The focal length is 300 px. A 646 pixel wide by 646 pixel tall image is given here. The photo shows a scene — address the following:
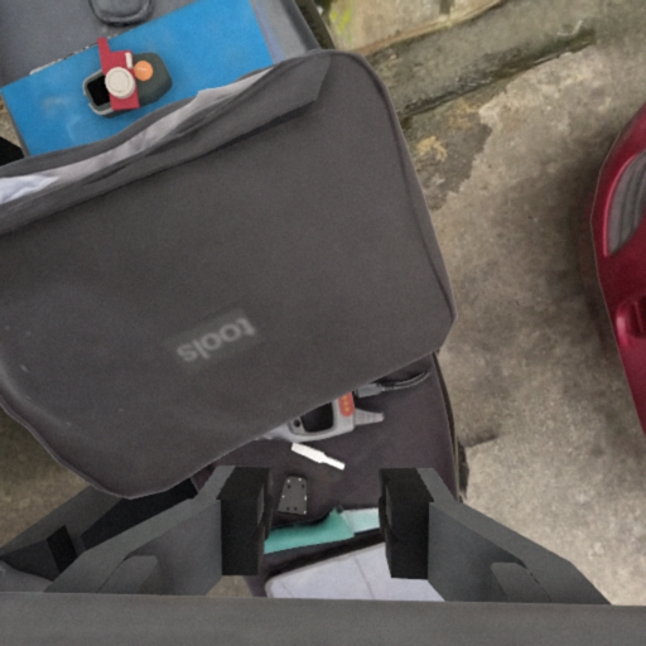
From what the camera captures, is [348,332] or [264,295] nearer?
[264,295]

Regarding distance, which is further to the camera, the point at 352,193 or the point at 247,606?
the point at 352,193

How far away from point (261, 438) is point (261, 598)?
240 millimetres

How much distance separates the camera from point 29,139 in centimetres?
20.7

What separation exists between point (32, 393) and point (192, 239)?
0.328 feet

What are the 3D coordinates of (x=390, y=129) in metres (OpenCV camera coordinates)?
(0.030, -0.085, 0.130)

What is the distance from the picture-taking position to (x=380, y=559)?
0.889 ft

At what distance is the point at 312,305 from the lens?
0.13 m

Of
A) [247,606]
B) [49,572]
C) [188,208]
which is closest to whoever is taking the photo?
[247,606]

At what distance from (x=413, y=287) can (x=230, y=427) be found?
128mm

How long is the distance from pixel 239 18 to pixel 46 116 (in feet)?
0.49

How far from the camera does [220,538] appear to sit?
2.59 inches

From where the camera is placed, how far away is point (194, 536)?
6.0 centimetres

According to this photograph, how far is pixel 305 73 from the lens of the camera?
4.31 inches

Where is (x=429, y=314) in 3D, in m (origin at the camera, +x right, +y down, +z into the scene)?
(0.063, -0.005, 0.175)

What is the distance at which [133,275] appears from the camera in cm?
11.6

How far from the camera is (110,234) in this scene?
0.11m
